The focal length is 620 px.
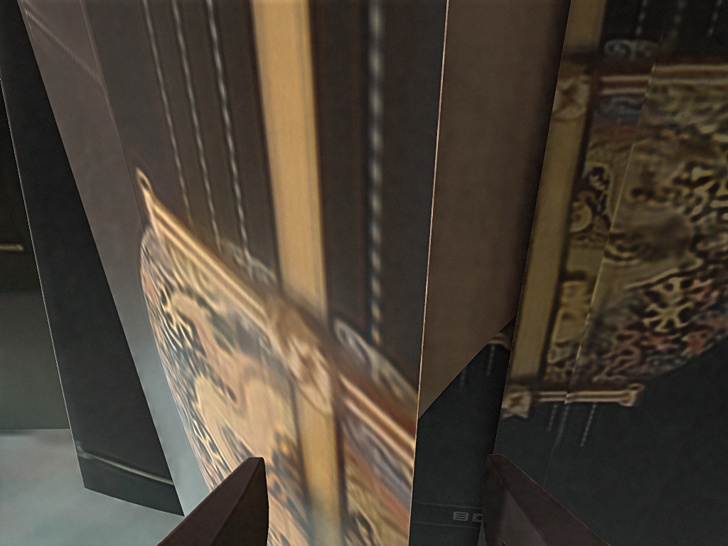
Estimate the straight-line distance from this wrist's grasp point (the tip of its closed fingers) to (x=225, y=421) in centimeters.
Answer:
3.7

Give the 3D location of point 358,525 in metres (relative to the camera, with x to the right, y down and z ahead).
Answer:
(-0.001, 0.037, 0.091)

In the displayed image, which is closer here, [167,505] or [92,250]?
[92,250]

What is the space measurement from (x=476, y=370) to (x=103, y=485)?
220 millimetres

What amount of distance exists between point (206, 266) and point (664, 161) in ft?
0.427

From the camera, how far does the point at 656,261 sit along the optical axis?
0.619 ft

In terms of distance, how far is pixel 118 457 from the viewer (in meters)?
0.312

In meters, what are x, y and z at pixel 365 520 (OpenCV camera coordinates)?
(0.000, 0.035, 0.088)

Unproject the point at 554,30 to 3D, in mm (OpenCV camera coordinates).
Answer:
(49, -62, 158)

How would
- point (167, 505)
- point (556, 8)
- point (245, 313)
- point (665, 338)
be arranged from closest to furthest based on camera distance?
1. point (245, 313)
2. point (556, 8)
3. point (665, 338)
4. point (167, 505)

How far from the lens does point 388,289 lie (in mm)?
60

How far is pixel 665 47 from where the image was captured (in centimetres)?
15.0

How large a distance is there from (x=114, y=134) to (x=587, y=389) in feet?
0.591

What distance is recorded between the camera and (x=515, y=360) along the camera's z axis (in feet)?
0.703

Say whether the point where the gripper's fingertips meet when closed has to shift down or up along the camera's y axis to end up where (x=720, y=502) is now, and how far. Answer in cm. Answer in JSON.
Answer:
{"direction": "down", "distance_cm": 6.0}

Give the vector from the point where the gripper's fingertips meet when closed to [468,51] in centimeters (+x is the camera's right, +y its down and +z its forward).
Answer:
(2.5, -9.5, 5.1)

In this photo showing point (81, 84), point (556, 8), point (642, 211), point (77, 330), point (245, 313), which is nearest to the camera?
point (245, 313)

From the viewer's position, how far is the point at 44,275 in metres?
0.246

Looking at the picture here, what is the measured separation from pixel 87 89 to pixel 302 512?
89 millimetres

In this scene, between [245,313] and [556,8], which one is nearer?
[245,313]

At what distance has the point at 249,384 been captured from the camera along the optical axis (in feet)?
0.349

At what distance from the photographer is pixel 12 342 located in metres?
0.371

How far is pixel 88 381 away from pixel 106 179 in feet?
0.565

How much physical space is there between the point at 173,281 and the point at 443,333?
125mm

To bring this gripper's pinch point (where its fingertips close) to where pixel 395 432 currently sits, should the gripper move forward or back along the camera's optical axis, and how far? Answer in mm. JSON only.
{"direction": "back", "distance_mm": 41}

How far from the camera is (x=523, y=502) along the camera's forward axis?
86 millimetres

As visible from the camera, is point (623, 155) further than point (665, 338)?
No
